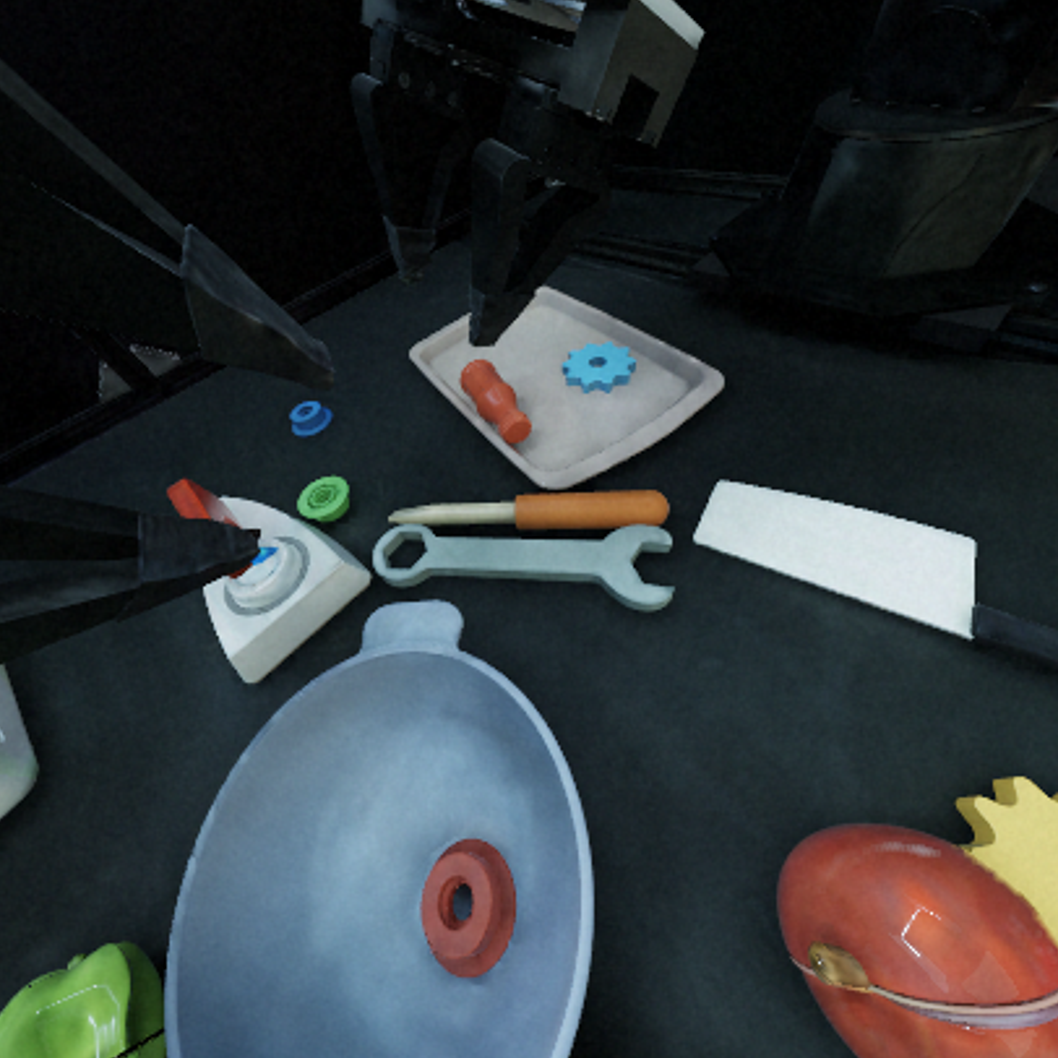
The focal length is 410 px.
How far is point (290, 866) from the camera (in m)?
0.147
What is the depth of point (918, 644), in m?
0.170
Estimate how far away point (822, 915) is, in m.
0.105
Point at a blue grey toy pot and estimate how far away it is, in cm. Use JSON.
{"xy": [298, 876], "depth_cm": 14.7}
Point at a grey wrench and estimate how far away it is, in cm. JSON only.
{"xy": [598, 566], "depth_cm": 20.5}
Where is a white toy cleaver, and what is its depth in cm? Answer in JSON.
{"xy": [861, 564], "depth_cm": 18.7}
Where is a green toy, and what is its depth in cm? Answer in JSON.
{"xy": [76, 1012], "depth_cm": 12.1}
